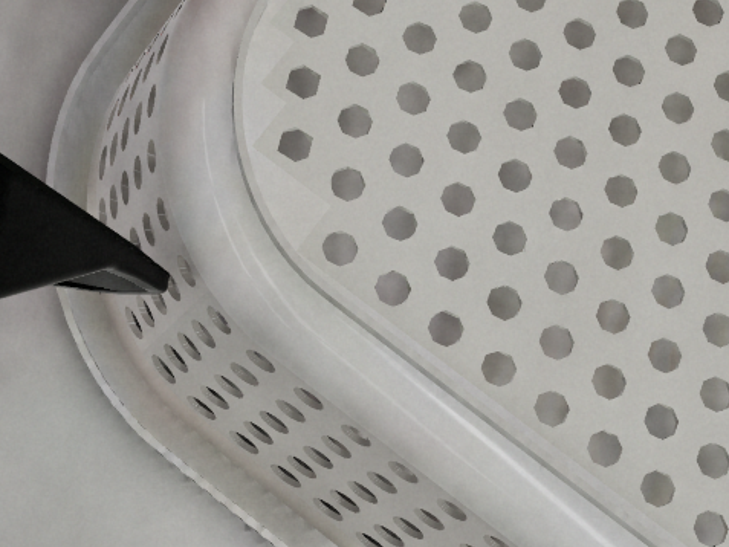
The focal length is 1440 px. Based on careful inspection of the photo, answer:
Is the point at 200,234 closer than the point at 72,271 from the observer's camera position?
No

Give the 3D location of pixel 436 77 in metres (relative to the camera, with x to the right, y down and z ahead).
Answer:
(0.014, -0.037, 0.273)

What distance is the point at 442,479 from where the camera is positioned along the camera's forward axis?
26.3 cm

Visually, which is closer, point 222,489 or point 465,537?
point 465,537

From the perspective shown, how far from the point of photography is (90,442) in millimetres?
331

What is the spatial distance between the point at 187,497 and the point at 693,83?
0.15 metres

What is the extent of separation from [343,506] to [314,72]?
9.5 cm

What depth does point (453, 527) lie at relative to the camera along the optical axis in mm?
278

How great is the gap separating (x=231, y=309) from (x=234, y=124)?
0.03 m

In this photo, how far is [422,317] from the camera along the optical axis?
0.860 ft

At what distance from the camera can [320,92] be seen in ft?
0.88

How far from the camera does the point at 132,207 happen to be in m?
0.29

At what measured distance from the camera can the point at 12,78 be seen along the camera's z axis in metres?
0.35

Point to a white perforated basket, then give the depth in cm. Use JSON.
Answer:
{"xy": [321, 323], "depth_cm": 25.9}

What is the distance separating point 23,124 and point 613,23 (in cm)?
14.5

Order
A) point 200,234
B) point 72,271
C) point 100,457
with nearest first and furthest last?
point 72,271, point 200,234, point 100,457

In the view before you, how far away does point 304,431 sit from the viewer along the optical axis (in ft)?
0.94

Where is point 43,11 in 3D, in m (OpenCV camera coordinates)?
(-0.078, -0.064, 0.351)
